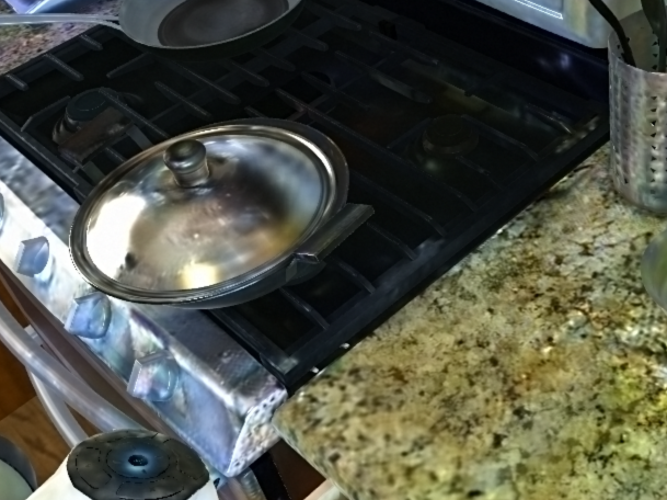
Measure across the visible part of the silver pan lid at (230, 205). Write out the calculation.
Real size ≈ 26.8 cm
Opposite edges: (71, 258), (336, 170)
Size in the image = sqrt((336 - 71)^2 + (258 - 170)^2) = 279 px
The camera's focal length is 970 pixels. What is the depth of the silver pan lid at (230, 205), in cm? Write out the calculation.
Depth = focal length * real size / size in the image = 970 * 26.8 / 279 = 93.2 cm
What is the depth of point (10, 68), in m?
1.424
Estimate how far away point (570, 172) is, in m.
1.091
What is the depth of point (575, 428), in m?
0.842
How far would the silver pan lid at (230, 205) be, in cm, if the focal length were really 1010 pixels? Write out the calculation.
Depth = focal length * real size / size in the image = 1010 * 26.8 / 279 = 97.0 cm
